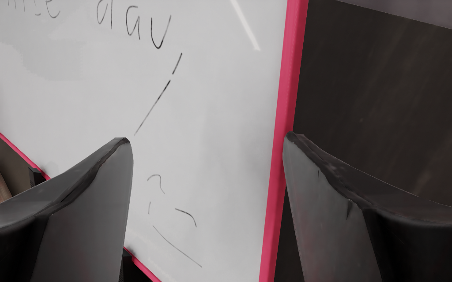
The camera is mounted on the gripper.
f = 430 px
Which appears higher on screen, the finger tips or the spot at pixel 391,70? the spot at pixel 391,70
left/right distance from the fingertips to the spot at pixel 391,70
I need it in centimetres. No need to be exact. 12 right
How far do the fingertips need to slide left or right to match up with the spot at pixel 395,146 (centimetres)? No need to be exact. 11 right
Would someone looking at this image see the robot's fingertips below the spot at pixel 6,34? yes
